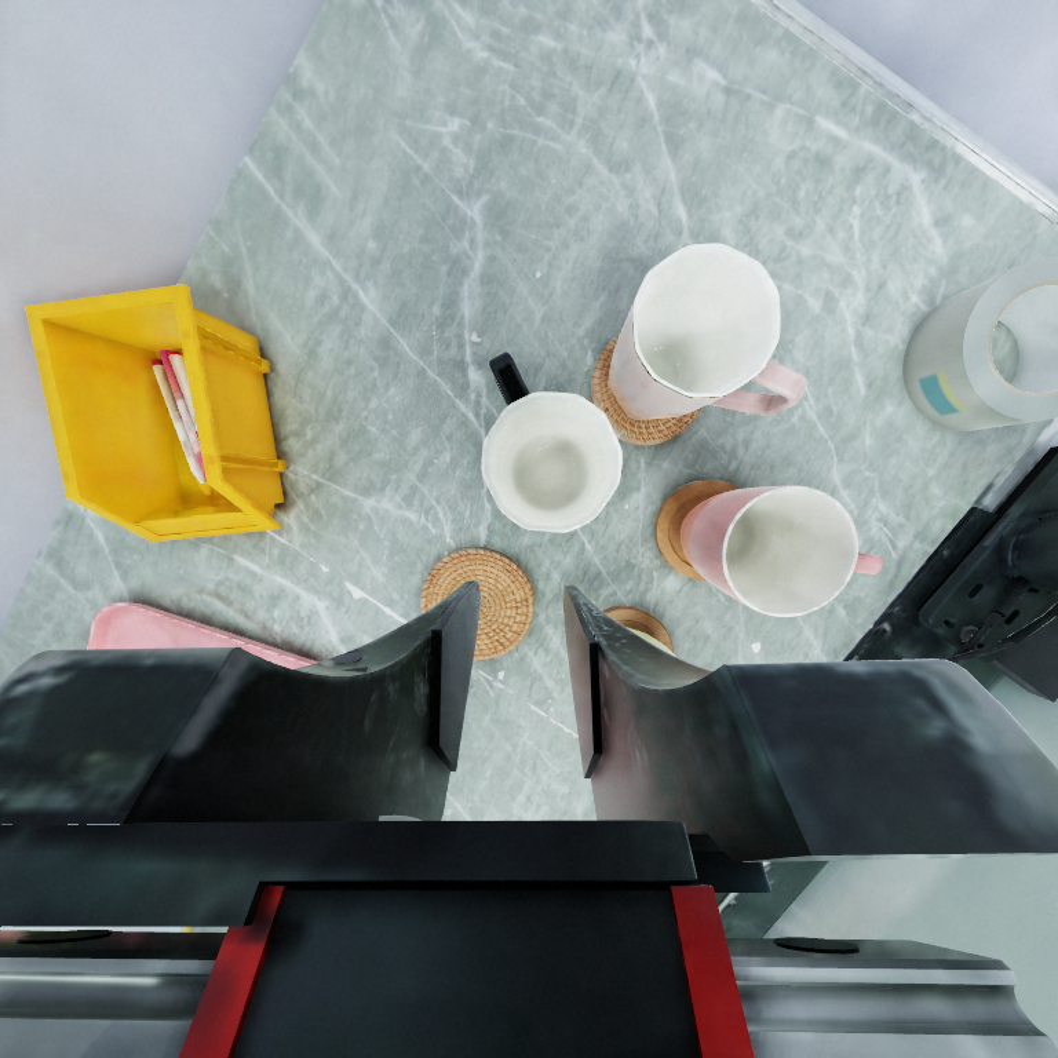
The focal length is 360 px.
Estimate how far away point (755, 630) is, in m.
0.340
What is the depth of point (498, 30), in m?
0.299
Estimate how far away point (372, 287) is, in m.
0.323
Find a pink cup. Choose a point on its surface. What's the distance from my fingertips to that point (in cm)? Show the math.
Where the fingertips would meet: at (520, 581), depth ≈ 14.2 cm
Pink cup: at (756, 548), depth ≈ 30.7 cm
Forward = object depth - fingertip depth = 30.7 - 14.2 = 16.5 cm
Right of the fingertips ≈ 19.8 cm
Down from the fingertips ≈ -0.3 cm
Distance = √(forward² + right² + down²) = √(16.5² + 19.8² + (-0.3)²) = 25.8 cm
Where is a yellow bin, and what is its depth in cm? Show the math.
Pixel: (95, 356)
Edges: (139, 290), (180, 538)
Size in the image = √((180 - 139)² + (538 - 290)²) = 251 px
Actual size ≈ 18.9 cm
Depth = focal length · actual size / size in the image = 360 · 18.9 / 251 = 27.1 cm
